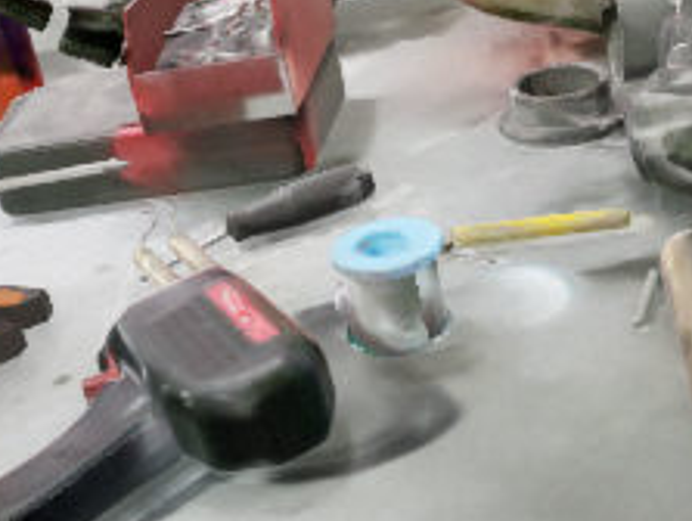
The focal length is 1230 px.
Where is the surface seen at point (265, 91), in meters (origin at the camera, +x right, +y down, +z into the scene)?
(-0.045, -0.093, 0.678)

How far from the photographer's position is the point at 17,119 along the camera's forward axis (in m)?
0.784

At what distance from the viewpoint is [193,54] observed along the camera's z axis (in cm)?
70.5

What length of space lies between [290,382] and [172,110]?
0.899 feet

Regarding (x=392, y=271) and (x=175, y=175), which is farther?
(x=175, y=175)

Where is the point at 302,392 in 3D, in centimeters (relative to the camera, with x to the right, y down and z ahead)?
(-1.7, 5.0, 46.4)

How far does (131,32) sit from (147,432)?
0.968ft

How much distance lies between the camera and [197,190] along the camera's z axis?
73.4cm

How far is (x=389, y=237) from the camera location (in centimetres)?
54.7

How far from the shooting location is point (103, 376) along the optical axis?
51.7cm

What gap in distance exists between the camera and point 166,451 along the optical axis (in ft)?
1.574

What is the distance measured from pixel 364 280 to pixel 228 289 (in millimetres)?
58

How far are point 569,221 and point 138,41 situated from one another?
0.871ft

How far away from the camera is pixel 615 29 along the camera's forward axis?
788mm

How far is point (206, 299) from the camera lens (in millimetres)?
523
